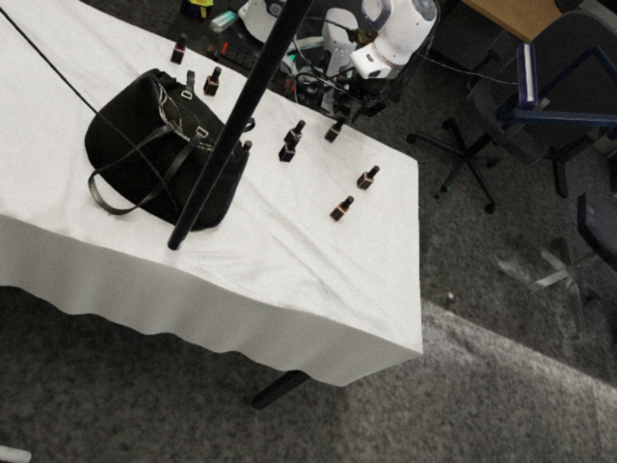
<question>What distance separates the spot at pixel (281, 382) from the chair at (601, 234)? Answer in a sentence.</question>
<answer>The chair at (601, 234) lies at a distance from the spot at pixel (281, 382) of about 5.6 ft.</answer>
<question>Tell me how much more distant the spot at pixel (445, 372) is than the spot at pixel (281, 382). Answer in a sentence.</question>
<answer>From the viewpoint, the spot at pixel (445, 372) is farther than the spot at pixel (281, 382) by approximately 2.2 ft.</answer>
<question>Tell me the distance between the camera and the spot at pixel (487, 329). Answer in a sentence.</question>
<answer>From the lens, the spot at pixel (487, 329) is about 8.2 ft away.</answer>
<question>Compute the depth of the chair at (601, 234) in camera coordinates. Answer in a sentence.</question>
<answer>Along the camera's viewing axis, the chair at (601, 234) is 8.0 ft out.</answer>
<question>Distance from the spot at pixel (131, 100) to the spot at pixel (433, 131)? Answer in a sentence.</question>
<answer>The distance from the spot at pixel (433, 131) to the spot at pixel (131, 100) is 7.8 ft.</answer>
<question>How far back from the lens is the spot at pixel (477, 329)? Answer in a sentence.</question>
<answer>The depth at the spot at pixel (477, 329) is 8.1 ft.</answer>
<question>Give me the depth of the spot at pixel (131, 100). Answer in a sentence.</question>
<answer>The estimated depth of the spot at pixel (131, 100) from the camera is 3.3 ft.</answer>
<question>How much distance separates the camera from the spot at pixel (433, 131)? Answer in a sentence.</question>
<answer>The distance from the camera to the spot at pixel (433, 131) is 10.2 ft.</answer>
